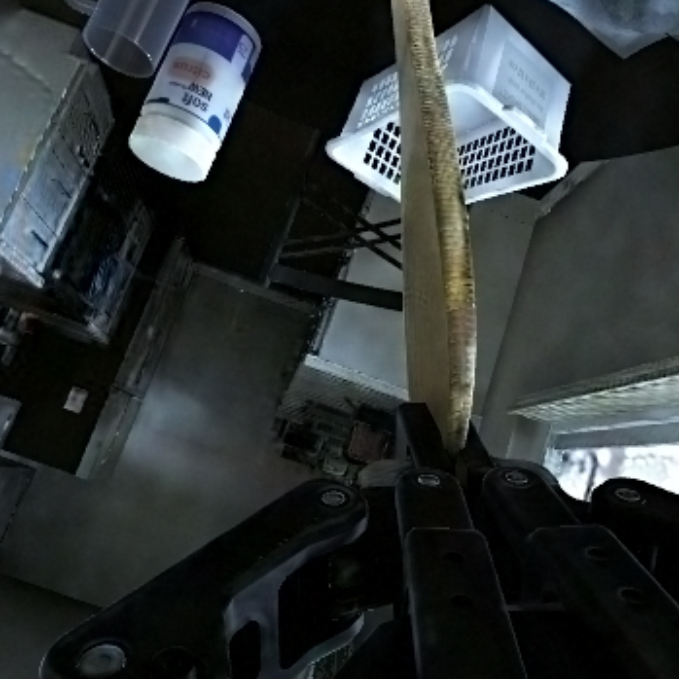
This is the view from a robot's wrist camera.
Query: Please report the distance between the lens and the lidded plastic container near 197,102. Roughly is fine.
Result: 82 cm.
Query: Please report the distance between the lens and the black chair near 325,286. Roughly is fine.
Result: 154 cm.
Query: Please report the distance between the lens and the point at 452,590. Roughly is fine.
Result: 9 cm.
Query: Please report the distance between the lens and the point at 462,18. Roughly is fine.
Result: 74 cm.
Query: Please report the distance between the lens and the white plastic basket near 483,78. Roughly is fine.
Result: 69 cm.
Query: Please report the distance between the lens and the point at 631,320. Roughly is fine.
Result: 153 cm.
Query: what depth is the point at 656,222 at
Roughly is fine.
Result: 158 cm.
